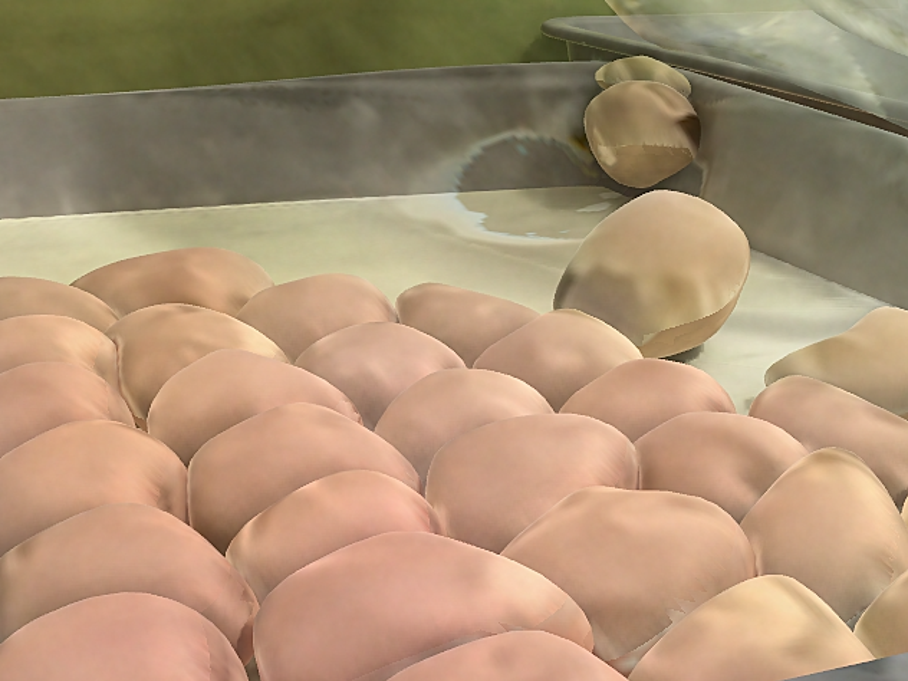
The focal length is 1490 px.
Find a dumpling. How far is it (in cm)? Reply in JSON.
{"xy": [627, 276], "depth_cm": 29.1}
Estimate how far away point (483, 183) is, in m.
0.453
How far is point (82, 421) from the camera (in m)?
0.204
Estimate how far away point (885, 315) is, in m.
0.285
